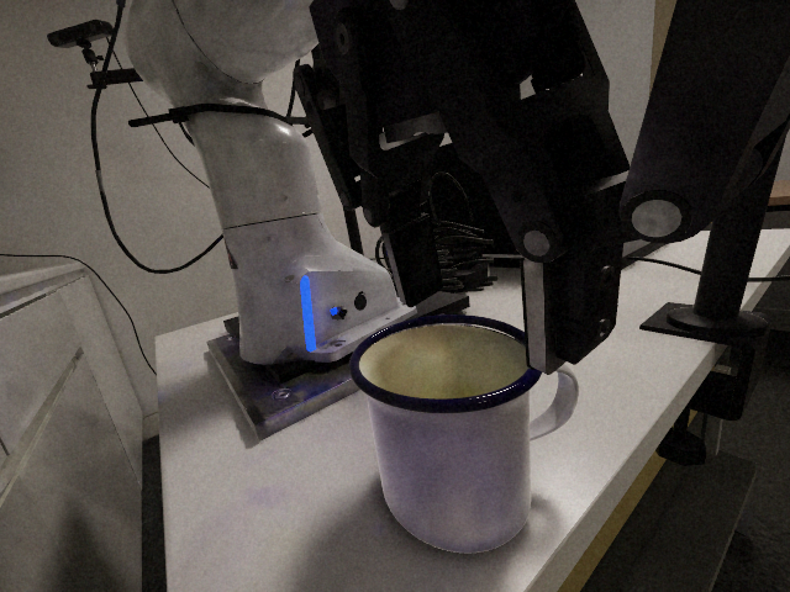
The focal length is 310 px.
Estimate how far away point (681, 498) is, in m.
0.564
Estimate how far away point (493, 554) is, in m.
0.143
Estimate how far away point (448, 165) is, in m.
0.660
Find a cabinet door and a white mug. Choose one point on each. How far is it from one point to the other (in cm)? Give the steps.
Cabinet door: pixel (98, 554), depth: about 57.8 cm
White mug: pixel (469, 416), depth: about 12.0 cm
Gap in the image plane: about 67.0 cm
Depth gap = 57.8 - 12.0 = 45.8 cm
Total distance = sqrt(gap in the image plane^2 + depth gap^2) = sqrt(67.0^2 + 45.8^2) = 81.2 cm
